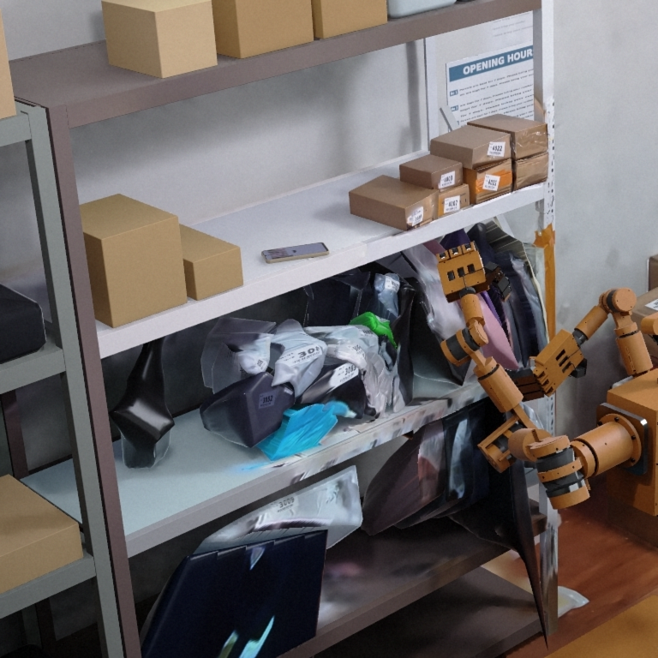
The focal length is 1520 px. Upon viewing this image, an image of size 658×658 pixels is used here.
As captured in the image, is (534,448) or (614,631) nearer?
(534,448)

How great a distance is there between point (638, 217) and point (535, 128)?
1431 millimetres

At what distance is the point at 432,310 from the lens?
166.85 inches

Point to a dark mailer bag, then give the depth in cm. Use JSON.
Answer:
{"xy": [224, 416], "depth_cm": 403.1}

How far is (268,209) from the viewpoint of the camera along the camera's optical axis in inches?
166.29

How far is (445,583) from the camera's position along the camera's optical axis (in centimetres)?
448.7

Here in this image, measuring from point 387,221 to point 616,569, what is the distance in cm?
183.9

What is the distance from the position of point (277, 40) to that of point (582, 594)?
2.39 meters

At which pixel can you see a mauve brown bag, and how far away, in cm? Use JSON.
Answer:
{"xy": [420, 463], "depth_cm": 432.8}

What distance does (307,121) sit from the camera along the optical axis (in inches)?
172.38

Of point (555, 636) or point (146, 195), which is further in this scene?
point (555, 636)

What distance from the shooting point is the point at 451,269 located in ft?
13.30

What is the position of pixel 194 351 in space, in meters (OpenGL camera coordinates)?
(-0.384, -0.065, -4.343)

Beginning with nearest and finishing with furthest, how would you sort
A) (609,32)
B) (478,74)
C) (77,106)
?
1. (77,106)
2. (478,74)
3. (609,32)

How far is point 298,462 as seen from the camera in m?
3.99

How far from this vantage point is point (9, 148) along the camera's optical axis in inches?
149.40

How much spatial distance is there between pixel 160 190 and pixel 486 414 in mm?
1165

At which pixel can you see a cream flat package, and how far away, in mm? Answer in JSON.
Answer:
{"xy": [505, 241], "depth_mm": 4381}

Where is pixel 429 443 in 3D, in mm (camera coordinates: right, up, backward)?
(288, -328, -4344)

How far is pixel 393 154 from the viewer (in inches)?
182.25
